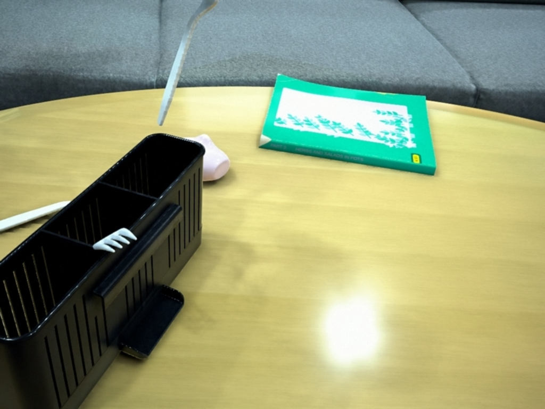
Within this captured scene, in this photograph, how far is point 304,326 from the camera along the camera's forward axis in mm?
526

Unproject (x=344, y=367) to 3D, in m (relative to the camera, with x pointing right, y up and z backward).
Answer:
(0.061, -0.139, -0.494)

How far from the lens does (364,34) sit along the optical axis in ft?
4.635

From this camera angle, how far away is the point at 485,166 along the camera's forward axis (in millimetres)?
783

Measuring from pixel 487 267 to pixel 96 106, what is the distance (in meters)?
0.547

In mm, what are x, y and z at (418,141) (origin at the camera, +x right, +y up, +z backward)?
(198, 85, -788)

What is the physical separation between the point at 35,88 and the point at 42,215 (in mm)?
633

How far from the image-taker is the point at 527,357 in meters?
0.524

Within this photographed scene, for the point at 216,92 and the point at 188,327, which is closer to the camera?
the point at 188,327

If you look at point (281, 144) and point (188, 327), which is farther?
point (281, 144)

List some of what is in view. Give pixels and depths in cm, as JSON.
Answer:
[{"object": "white fork", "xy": [27, 218], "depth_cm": 59.1}, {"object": "green book", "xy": [344, 124], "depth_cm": 80.5}, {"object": "plastic utensil", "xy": [205, 6], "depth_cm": 46.5}]

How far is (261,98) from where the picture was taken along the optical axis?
0.875m

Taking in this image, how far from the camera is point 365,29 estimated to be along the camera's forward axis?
144.8 centimetres

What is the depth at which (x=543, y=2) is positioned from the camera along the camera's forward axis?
1795 millimetres

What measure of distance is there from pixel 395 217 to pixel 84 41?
0.878 metres

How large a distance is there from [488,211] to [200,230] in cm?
35.3

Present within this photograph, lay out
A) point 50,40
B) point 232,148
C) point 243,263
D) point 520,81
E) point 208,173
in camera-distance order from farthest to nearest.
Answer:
point 520,81 → point 50,40 → point 232,148 → point 208,173 → point 243,263

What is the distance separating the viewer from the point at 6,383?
0.377m
